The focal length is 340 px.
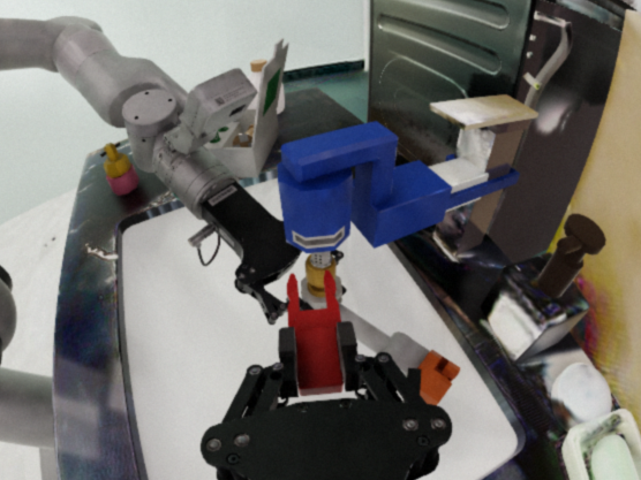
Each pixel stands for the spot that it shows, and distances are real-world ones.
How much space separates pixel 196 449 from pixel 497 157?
418mm

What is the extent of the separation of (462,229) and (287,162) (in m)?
0.209

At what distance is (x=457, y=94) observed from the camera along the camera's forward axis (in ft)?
2.055

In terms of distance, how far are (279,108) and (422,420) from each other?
578 millimetres

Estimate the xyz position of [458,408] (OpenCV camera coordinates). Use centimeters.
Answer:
(14.5, 16.9, 30.4)

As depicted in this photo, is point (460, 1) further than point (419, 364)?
Yes

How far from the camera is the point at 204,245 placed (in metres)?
0.477

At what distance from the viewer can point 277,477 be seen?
89 millimetres

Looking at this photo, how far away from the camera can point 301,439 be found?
10.3 centimetres

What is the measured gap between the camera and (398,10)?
67.7 cm

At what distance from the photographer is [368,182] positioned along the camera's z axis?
22.5cm

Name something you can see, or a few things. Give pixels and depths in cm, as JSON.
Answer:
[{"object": "white disc", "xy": [568, 391], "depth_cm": 21.9}, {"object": "pump bottle", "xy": [552, 297], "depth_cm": 23.2}, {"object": "blue attachment", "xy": [374, 208], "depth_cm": 23.1}, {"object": "tap", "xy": [475, 160], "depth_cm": 27.6}]

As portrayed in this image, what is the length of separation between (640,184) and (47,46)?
0.726 meters

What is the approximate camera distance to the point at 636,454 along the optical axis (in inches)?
6.52

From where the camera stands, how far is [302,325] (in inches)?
7.14

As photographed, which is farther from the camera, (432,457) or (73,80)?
(73,80)

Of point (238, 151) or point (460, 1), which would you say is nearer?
point (238, 151)

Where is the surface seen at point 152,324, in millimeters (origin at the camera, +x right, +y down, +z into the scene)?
(-209, 102, 383)
